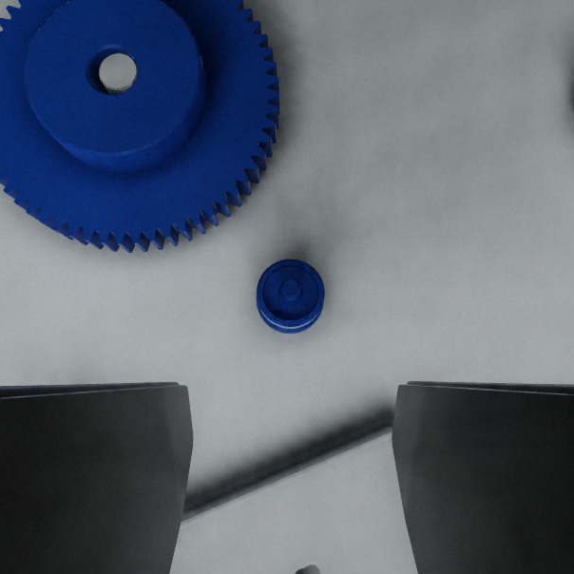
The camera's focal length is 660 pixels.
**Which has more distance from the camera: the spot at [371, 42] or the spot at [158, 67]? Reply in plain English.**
Out of the spot at [158, 67] and the spot at [371, 42], the one further from the camera is the spot at [371, 42].

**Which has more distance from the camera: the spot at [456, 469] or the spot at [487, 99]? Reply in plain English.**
Out of the spot at [487, 99] and the spot at [456, 469], the one further from the camera is the spot at [487, 99].

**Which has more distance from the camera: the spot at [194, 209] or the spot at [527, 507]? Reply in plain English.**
Out of the spot at [527, 507] and the spot at [194, 209], the one further from the camera is the spot at [194, 209].

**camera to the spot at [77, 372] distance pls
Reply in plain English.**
The spot at [77, 372] lies at roughly 13.9 cm from the camera.

